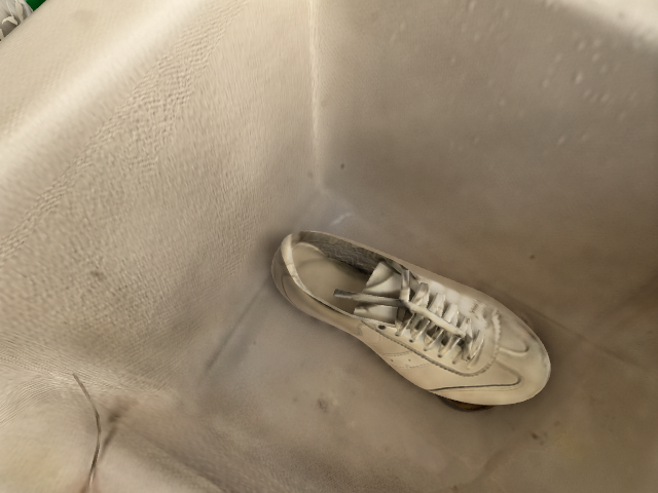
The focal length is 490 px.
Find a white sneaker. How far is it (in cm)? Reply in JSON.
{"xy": [492, 357], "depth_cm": 38.9}
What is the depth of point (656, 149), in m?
0.257
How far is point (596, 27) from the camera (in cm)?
22.3
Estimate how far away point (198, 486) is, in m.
0.233
